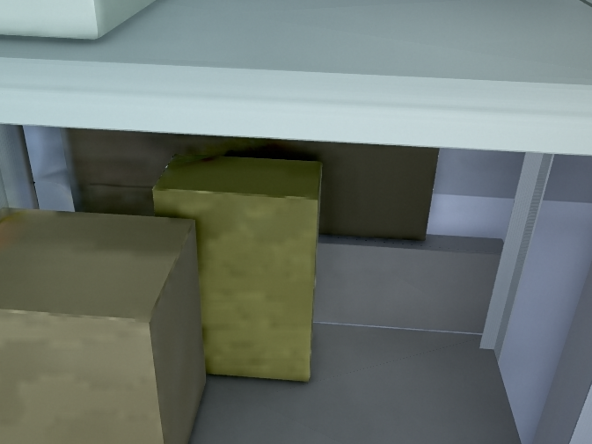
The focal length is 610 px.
**The big carton at <84, 392>: more than 180 cm from the lens or not?
A. Yes B. No**
B.

**Is the spot at pixel <323, 187> in front of the spot at pixel <511, 10>, as seen from the camera?
A. No B. Yes**
A.

**Given the spot at pixel <324, 69> and the spot at pixel <402, 227>, return the one farther from the camera.
A. the spot at pixel <324, 69> B. the spot at pixel <402, 227>**
B.

**Report the depth value at the spot at pixel <427, 182>.
A. 75.4 cm B. 109.0 cm**
B.

